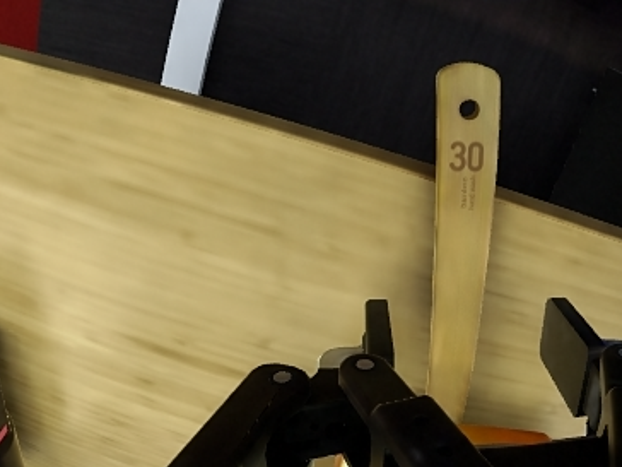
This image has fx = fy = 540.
Tell me the distance from the camera to the surface at (363, 390). Answer: Roughly 4.3 in
Tell me the distance from the camera to the wooden spatula @ (463, 187). Answer: Roughly 7.8 in
Tell me the distance from the camera to the surface at (115, 189). Answer: Roughly 8.9 in
Tell me the distance from the camera to the surface at (428, 425). Answer: Roughly 3.5 in
Tell me the distance from the camera to the surface at (334, 91). Answer: Roughly 38.8 in
Tell me the distance from the camera to the surface at (219, 70). Answer: Roughly 38.9 in
